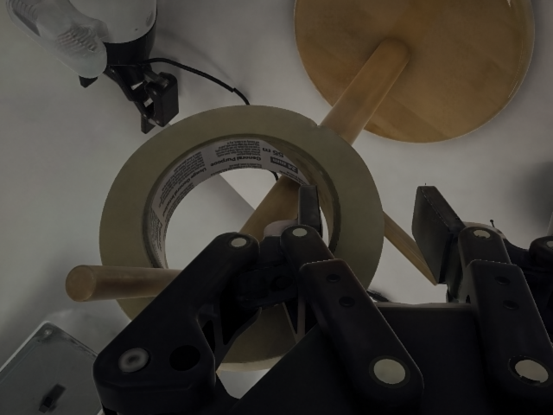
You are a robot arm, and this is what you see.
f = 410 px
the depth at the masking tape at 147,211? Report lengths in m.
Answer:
0.170 m
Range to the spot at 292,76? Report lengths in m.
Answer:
0.373 m
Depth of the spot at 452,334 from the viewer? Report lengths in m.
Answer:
0.089 m
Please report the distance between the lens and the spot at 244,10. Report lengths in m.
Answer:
0.346 m
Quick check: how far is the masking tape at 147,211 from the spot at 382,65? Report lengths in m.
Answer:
0.176 m
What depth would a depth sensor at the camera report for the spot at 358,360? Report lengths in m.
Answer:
0.075 m
